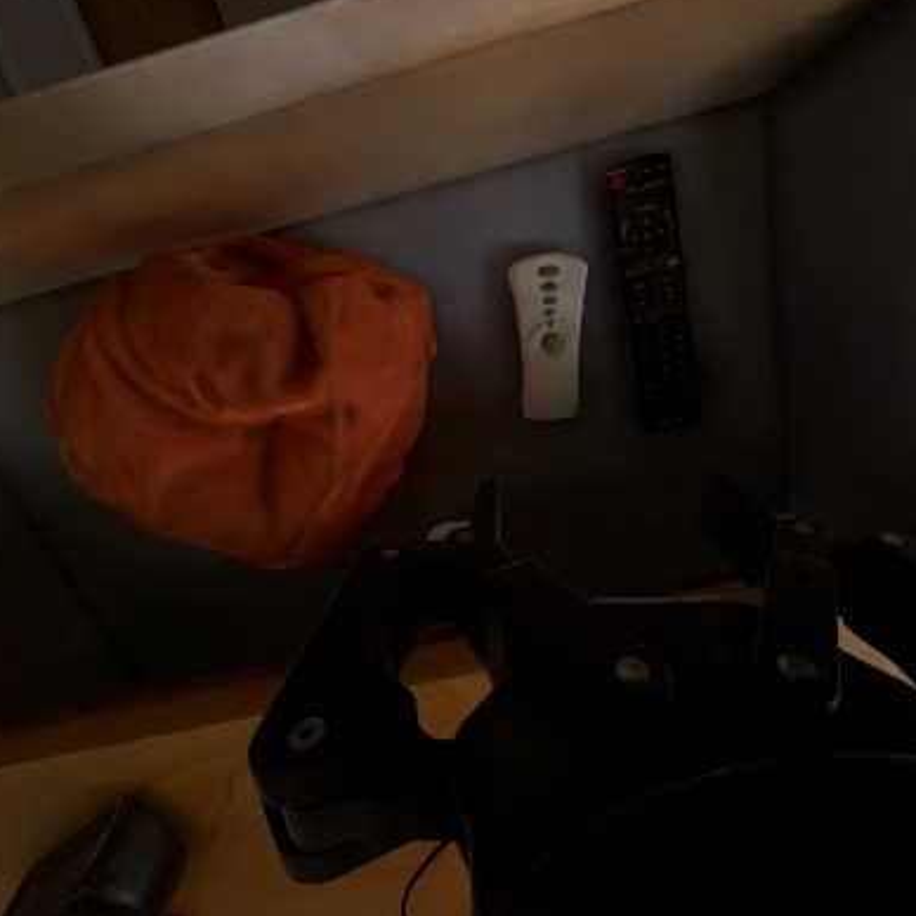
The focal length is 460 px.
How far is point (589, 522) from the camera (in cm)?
45.0
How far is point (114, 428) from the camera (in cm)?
26.9
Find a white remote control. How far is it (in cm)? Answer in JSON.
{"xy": [560, 301], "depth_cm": 35.0}
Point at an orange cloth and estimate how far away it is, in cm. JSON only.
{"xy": [223, 388], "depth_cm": 24.7}
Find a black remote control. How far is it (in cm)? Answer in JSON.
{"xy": [645, 208], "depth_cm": 33.6}
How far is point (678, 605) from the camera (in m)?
0.096
